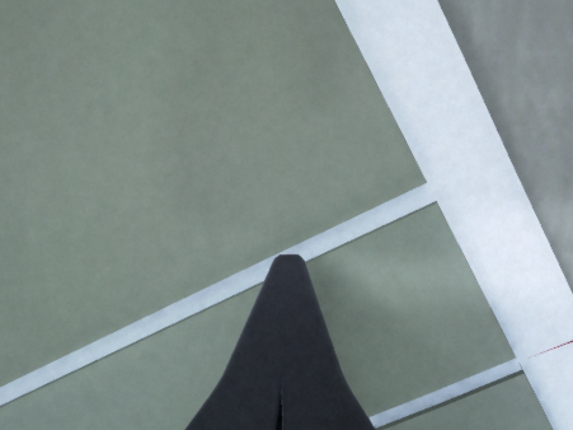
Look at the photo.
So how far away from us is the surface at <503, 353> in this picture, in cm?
Roughly 13.1 cm.
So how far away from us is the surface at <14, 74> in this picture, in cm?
Roughly 12.5 cm.
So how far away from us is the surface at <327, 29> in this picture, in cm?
Roughly 11.3 cm.
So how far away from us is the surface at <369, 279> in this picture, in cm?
Roughly 12.9 cm.
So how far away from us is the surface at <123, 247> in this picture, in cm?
Roughly 13.5 cm.
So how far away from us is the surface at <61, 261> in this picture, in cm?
Roughly 13.8 cm.
